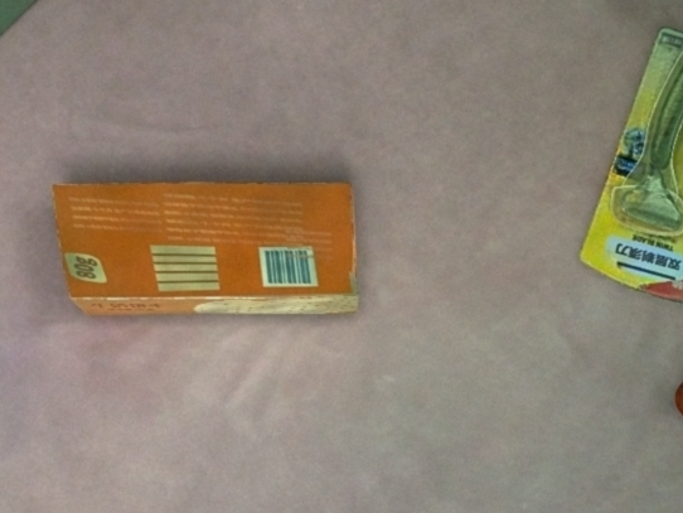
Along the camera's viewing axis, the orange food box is 102.9 centimetres out.
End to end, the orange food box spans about 21.0 centimetres.
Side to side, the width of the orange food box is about 9.5 centimetres.
